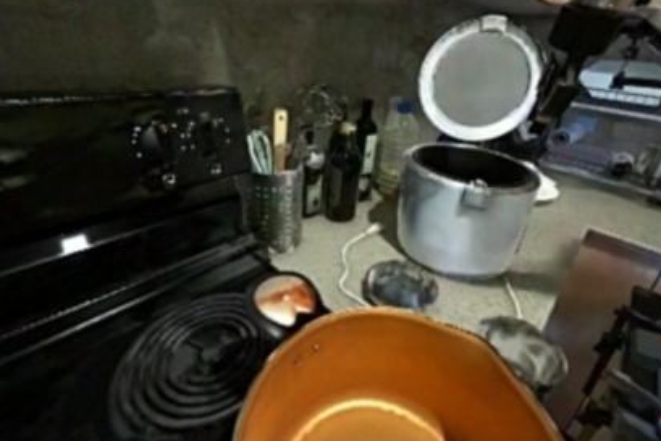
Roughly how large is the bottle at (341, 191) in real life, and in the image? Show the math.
True size ≈ 21.2 cm
Edges: (339, 222), (347, 137)
Size in pixels = sqrt((347 - 339)^2 + (222 - 137)^2) = 85 px
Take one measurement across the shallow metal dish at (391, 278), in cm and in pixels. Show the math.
True size ≈ 13.2 cm
Edges: (365, 279), (437, 291)
Size in pixels = sqrt((437 - 365)^2 + (291 - 279)^2) = 73 px
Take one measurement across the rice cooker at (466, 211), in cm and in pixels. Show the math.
True size ≈ 24.8 cm
Edges: (399, 192), (525, 228)
Size in pixels = sqrt((525 - 399)^2 + (228 - 192)^2) = 131 px
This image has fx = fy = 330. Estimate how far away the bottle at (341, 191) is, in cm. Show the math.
Depth = focal length * true size / size in pixels = 330 * 21.2 / 85 = 82.3 cm
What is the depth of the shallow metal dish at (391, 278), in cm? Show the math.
Depth = focal length * true size / size in pixels = 330 * 13.2 / 73 = 59.7 cm
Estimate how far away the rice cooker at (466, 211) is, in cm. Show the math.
Depth = focal length * true size / size in pixels = 330 * 24.8 / 131 = 62.5 cm
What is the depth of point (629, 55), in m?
0.79
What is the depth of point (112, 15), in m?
0.47
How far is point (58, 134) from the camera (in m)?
0.39
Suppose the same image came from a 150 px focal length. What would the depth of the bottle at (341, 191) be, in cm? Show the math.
Depth = focal length * true size / size in pixels = 150 * 21.2 / 85 = 37.4 cm
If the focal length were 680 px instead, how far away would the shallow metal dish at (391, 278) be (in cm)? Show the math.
Depth = focal length * true size / size in pixels = 680 * 13.2 / 73 = 123.0 cm
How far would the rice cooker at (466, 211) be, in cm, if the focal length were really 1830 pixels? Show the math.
Depth = focal length * true size / size in pixels = 1830 * 24.8 / 131 = 346.4 cm
